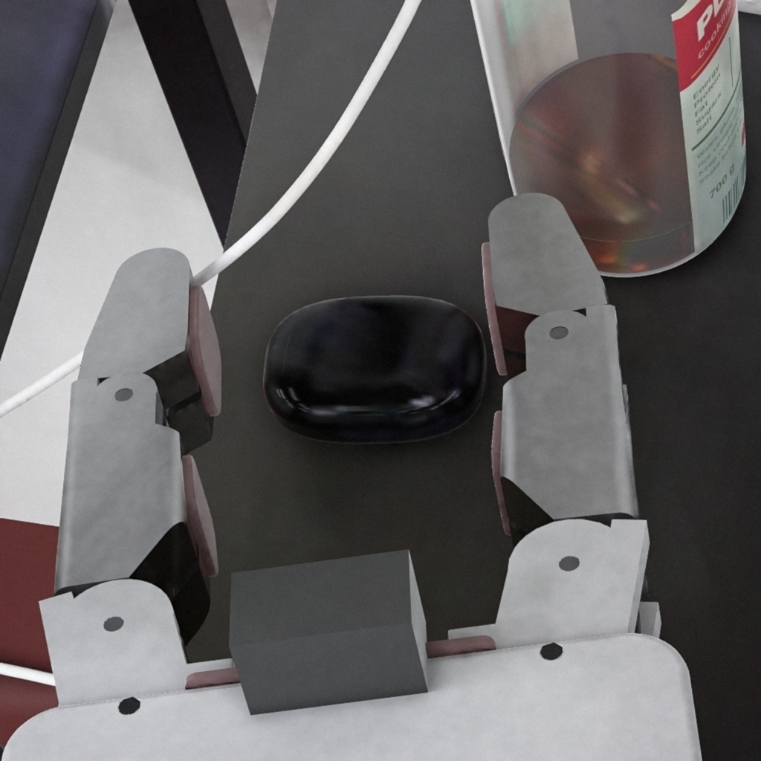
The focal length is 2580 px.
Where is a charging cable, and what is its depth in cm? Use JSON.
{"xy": [401, 29], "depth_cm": 66.5}
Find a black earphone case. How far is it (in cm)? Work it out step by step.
Location: (424, 347)
Opposite edges: (264, 369), (486, 369)
Apparent span = 486 − 264 = 222 px
Physical span ≈ 6.4 cm
Distance = focal length × physical span / apparent span = 2580 × 6.4 / 222 = 74.4 cm
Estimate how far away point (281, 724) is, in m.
0.570
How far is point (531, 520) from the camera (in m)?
0.619
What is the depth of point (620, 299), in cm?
75.5
